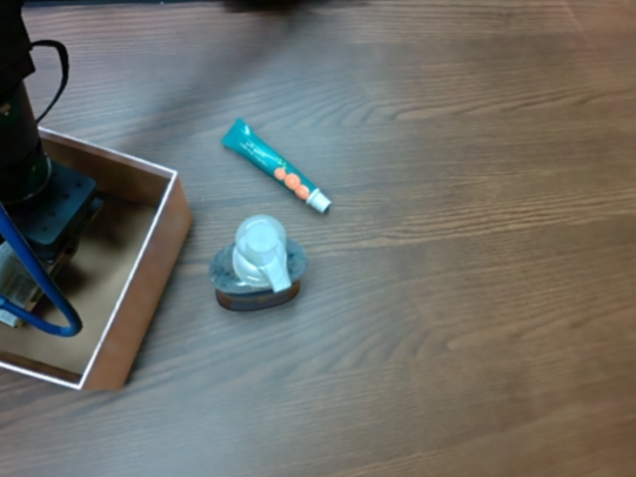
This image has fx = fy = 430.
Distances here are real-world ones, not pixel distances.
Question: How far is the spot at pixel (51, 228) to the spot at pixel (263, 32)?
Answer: 382 mm

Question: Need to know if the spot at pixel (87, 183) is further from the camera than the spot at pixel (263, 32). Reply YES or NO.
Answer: NO

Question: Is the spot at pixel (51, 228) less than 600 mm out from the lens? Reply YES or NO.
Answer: YES

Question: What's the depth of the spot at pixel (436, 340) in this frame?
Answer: 452 mm

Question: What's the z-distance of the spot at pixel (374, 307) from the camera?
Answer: 454 mm

